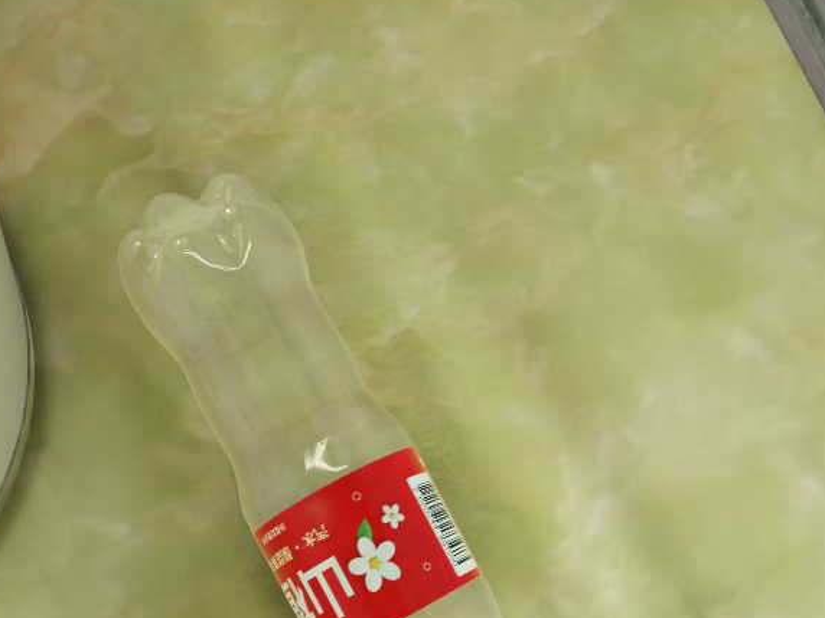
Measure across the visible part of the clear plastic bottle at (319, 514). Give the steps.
Physical size ~ 5.8 cm
Edges: (259, 547), (422, 460)
Apparent size = sqrt((422 - 259)**2 + (547 - 460)**2) = 185 px
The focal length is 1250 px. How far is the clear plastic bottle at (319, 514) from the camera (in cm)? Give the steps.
Distance from the camera = focal length * physical size / apparent size = 1250 * 5.8 / 185 = 39.2 cm
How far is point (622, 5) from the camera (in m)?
0.52
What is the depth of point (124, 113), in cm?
47.0
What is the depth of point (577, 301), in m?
0.48
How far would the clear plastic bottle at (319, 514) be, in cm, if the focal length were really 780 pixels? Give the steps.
Distance from the camera = focal length * physical size / apparent size = 780 * 5.8 / 185 = 24.5 cm
